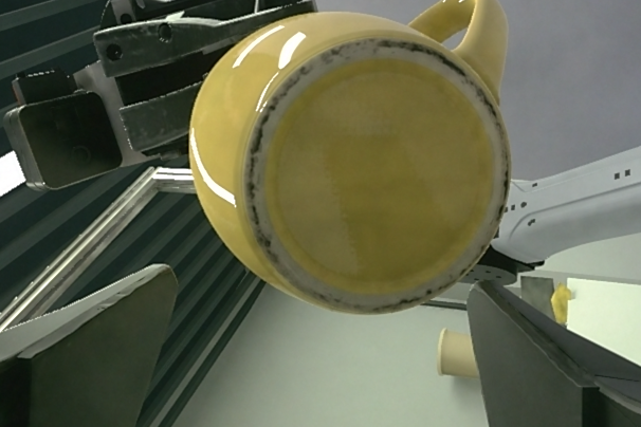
How far apart sideways are the gripper tips and the point at <529, 266>, and in what direction? Roughly is fine.
Should be 18 centimeters to the right.
Give me the fingertip distance to the point at <222, 77>. Roughly is fine.
Roughly 6 centimeters.
How much approach distance remains between the fingertips and the point at <529, 266>? Roughly is fine.
Something like 20 centimeters.
